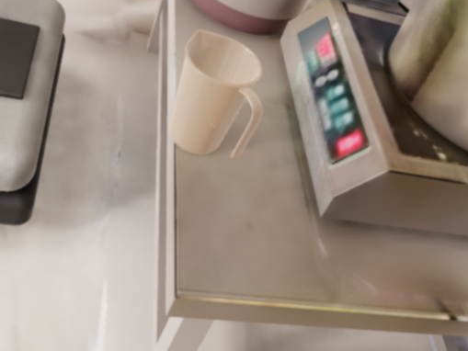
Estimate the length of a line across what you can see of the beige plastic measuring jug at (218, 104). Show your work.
Physical size ≈ 14.3 cm
Edges: (209, 152), (232, 38)
Apparent size = √((232 - 209)² + (152 - 38)²) = 116 px
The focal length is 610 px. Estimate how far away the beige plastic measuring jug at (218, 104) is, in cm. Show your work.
Distance from the camera = focal length · physical size / apparent size = 610 · 14.3 / 116 = 75.2 cm
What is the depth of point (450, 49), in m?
0.736
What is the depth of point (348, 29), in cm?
89.3
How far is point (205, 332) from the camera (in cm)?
73.5
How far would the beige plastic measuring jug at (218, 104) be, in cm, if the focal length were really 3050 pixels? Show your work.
Distance from the camera = focal length · physical size / apparent size = 3050 · 14.3 / 116 = 376.0 cm
